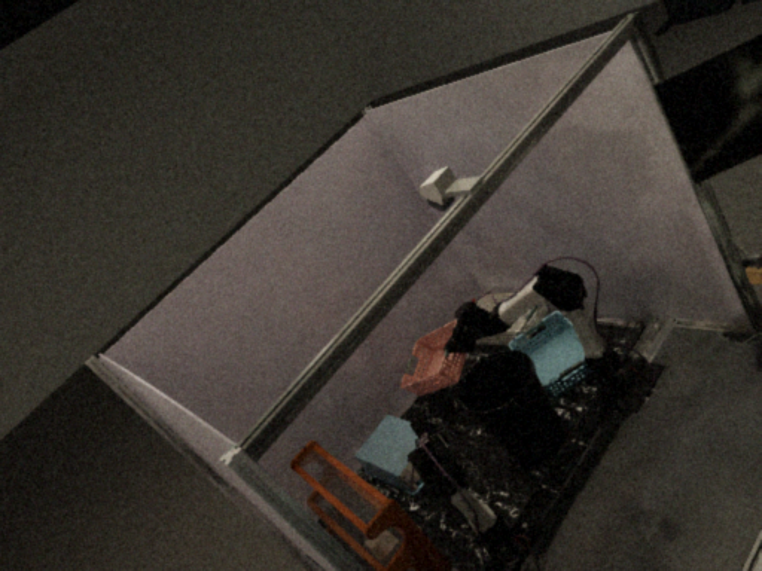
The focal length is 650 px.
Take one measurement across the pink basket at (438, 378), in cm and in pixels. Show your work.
Real size ≈ 27.8 cm
Opposite edges: (425, 394), (451, 321)
Size in the image = sqrt((451 - 425)^2 + (394 - 321)^2) = 77 px
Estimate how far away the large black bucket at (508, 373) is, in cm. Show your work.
Real size ≈ 33.7 cm
Opposite edges: (476, 363), (560, 448)
Size in the image = sqrt((560 - 476)^2 + (448 - 363)^2) = 120 px
Distance from the camera = focal length * real size / size in the image = 650 * 33.7 / 120 = 182.5 cm
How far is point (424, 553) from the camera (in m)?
1.705
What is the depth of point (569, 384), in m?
2.007
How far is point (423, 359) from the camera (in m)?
2.391
